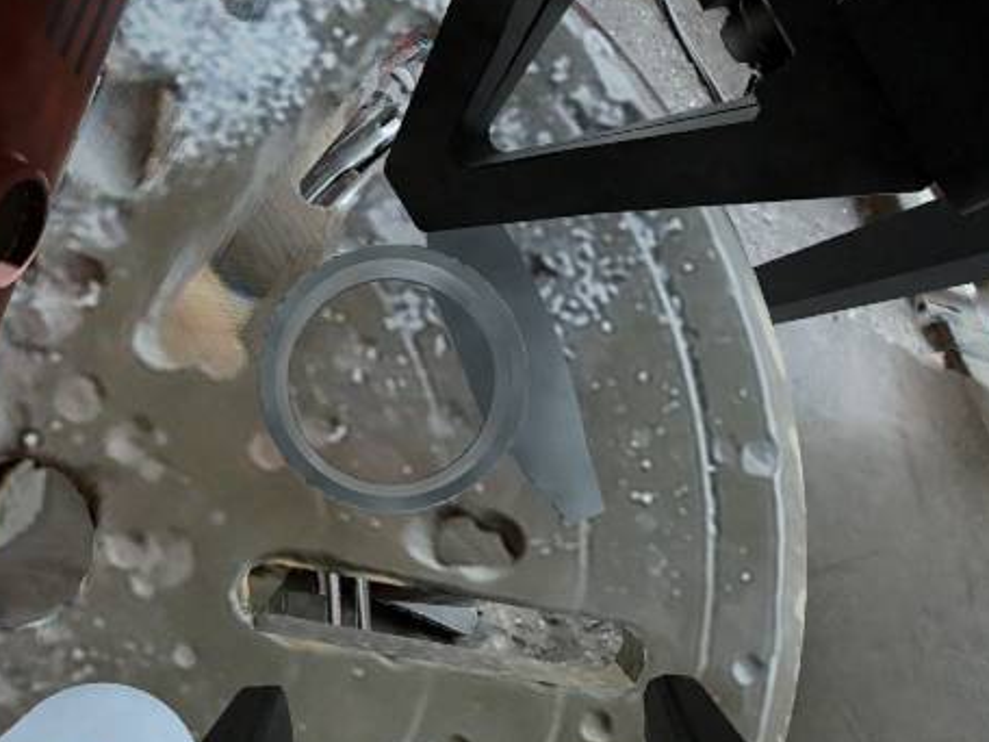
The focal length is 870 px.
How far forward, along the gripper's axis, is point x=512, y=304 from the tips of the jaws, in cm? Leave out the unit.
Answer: 6.7
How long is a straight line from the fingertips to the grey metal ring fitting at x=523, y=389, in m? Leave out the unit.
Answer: 0.047
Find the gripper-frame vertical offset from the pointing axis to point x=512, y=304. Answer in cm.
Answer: 1.9 up
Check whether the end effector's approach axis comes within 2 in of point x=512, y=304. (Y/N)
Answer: Y
